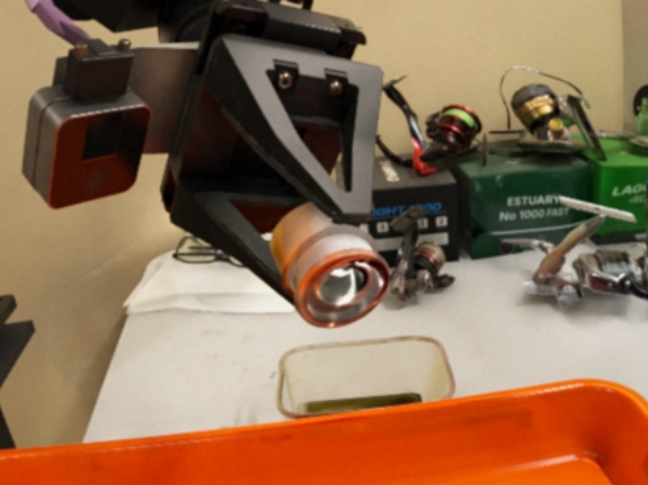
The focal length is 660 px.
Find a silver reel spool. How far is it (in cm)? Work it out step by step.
Position in the image: (310, 266)
Edges: (300, 205), (357, 320)
Span in the image = √((357 − 300)² + (320 − 205)²) = 128 px
True span ≈ 4.2 cm
Depth = focal length × true span / span in the image = 660 × 4.2 / 128 = 21.7 cm
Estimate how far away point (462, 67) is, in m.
0.729
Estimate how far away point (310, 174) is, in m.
0.207
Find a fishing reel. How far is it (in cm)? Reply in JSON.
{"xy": [560, 279], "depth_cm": 53.7}
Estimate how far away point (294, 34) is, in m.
0.236
